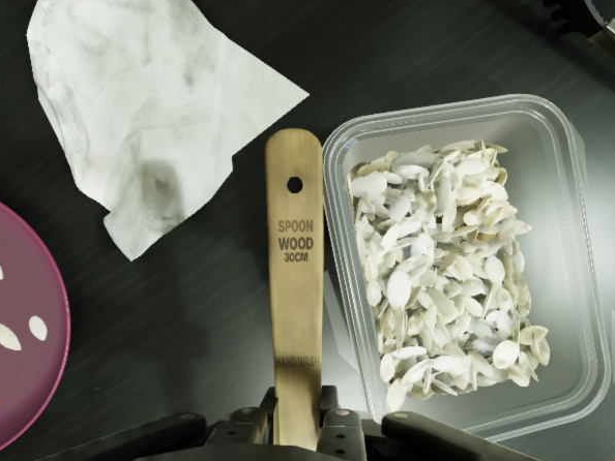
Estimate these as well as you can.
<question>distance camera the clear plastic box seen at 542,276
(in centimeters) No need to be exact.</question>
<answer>22 cm.</answer>
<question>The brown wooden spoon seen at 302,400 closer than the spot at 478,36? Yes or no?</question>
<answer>Yes.</answer>
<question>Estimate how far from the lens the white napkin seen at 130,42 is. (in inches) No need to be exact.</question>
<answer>10 in.</answer>
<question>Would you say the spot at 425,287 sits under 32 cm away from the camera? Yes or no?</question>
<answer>Yes.</answer>
